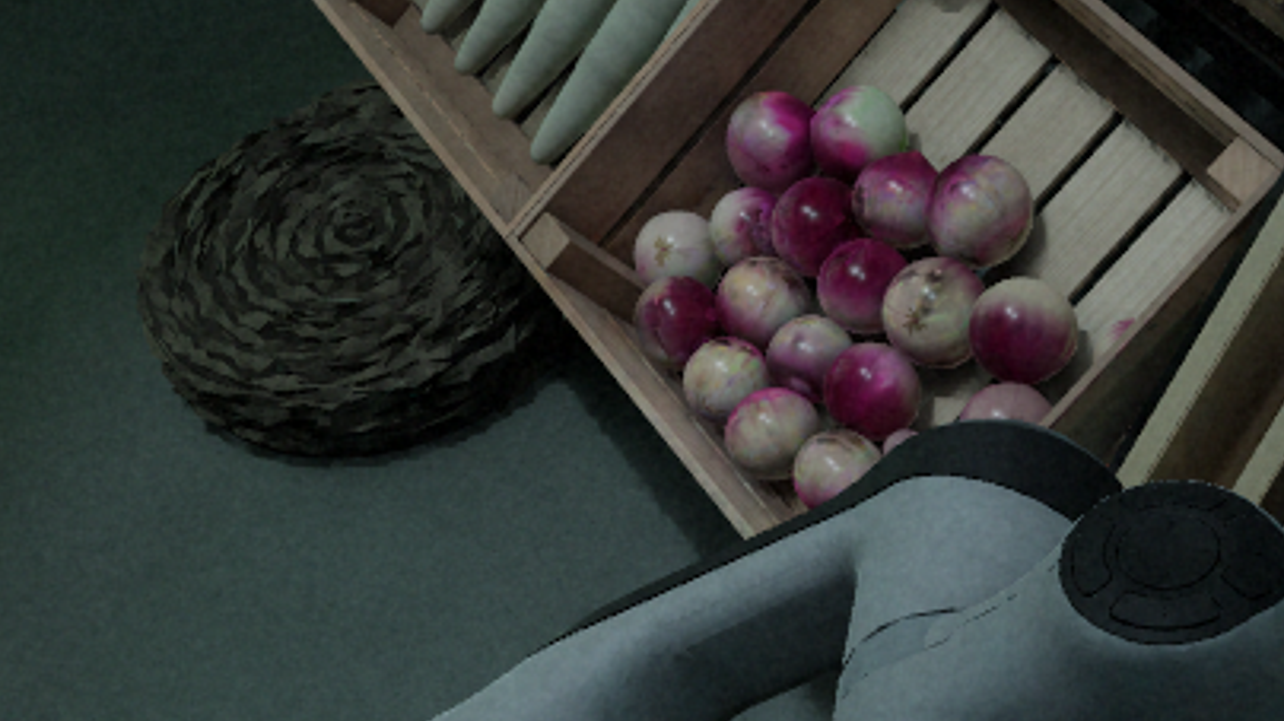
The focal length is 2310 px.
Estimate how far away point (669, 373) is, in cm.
157.1
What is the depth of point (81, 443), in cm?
220.9
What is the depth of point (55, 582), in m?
2.107
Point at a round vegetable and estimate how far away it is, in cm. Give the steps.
Pixel: (875, 131)
Opposite edges: (817, 159), (895, 105)
Size in pixels = sqrt((895 - 817)**2 + (159 - 105)**2) = 95 px
Actual size ~ 6.2 cm
Distance = focal length * actual size / size in pixels = 2310 * 6.2 / 95 = 150.8 cm
